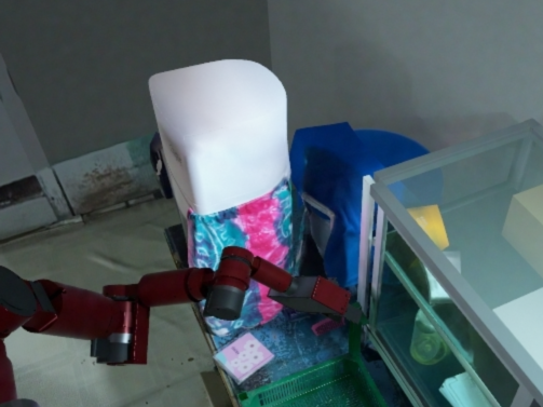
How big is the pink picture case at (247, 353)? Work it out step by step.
True span: about 10.9 cm
Endpoints: (225, 370), (262, 343)
Span in pixels = sqrt((262 - 225)^2 + (370 - 343)^2) = 46 px
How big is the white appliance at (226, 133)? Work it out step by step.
True span: about 30.0 cm
Endpoints: (210, 61), (242, 203)
Span in pixels = sqrt((242 - 210)^2 + (203 - 61)^2) = 146 px
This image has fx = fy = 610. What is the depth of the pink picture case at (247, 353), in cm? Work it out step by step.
Depth = focal length * true span / span in pixels = 610 * 10.9 / 46 = 144.5 cm
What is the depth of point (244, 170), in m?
1.194
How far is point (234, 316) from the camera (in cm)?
102.6
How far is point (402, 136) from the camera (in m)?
1.609
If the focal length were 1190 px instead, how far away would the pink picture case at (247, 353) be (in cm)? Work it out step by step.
Depth = focal length * true span / span in pixels = 1190 * 10.9 / 46 = 282.0 cm
